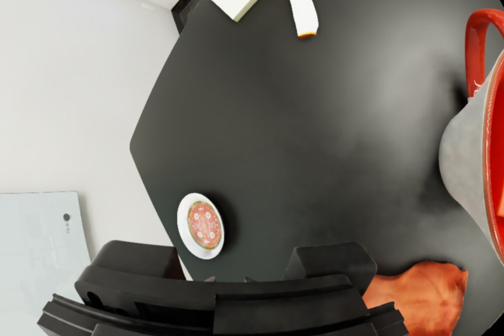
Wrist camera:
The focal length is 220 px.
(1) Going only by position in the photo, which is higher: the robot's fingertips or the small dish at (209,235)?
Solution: In the photo, the small dish at (209,235) appears higher than the robot's fingertips.
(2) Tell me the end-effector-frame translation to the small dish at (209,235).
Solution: The TCP reaches the small dish at (209,235) after a tool-frame translation of 2.6 centimetres to the left, 4.5 centimetres down and 11.4 centimetres forward.
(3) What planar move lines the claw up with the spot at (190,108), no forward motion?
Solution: Correction is 5.6 centimetres to the left and 10.4 centimetres up.
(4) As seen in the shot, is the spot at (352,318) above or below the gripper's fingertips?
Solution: In the shot, the spot at (352,318) is below the gripper's fingertips.
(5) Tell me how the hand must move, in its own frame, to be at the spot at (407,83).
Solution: To get to the spot at (407,83): 14.0 centimetres to the right, 14.8 centimetres up and 3.2 centimetres forward.
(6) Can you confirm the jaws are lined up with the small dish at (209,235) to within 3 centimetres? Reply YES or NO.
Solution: NO
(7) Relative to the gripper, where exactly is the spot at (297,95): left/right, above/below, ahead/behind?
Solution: 6.2 centimetres to the right, 12.6 centimetres up and 9.5 centimetres forward in the gripper frame.
